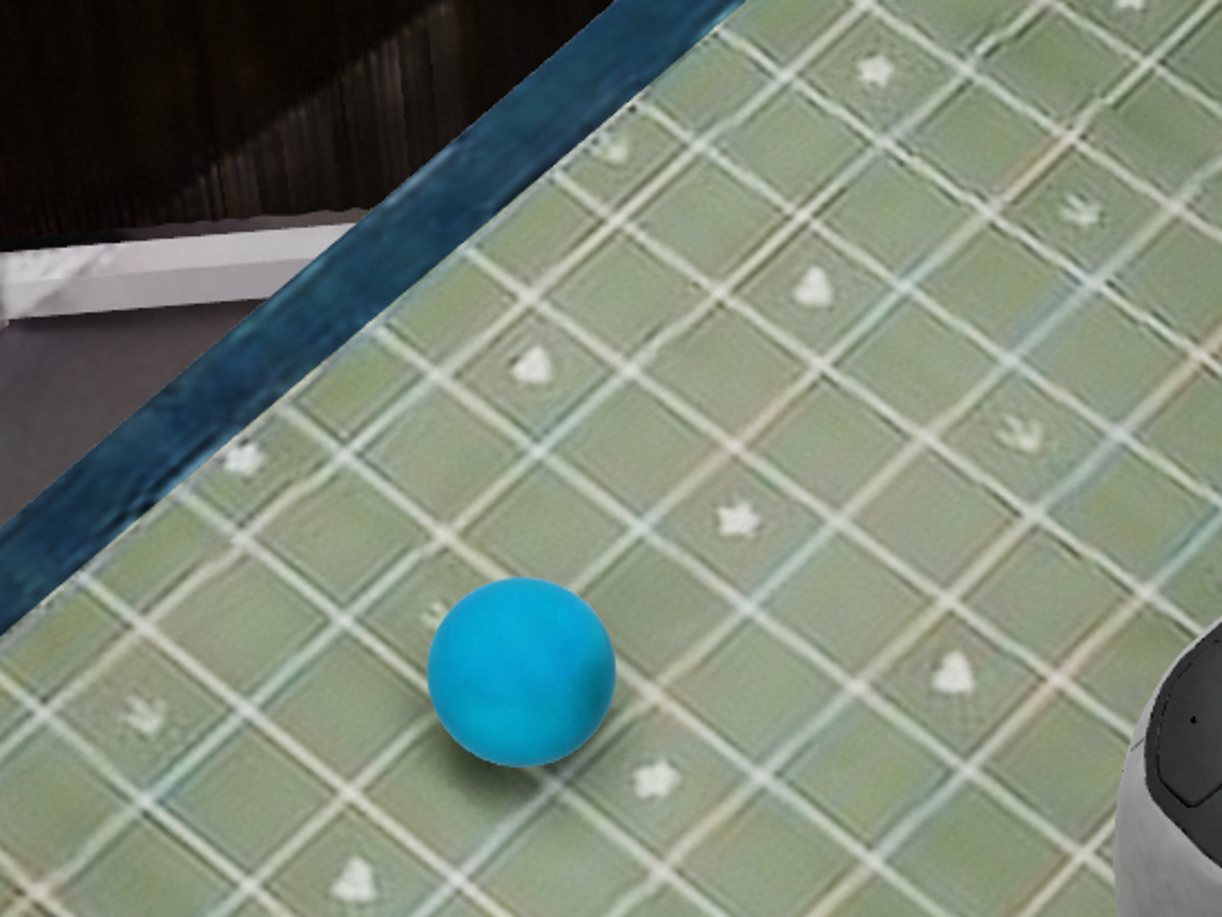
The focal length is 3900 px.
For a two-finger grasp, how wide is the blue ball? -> Approx. 0.2 feet.
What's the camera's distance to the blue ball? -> Approx. 4.2 feet.
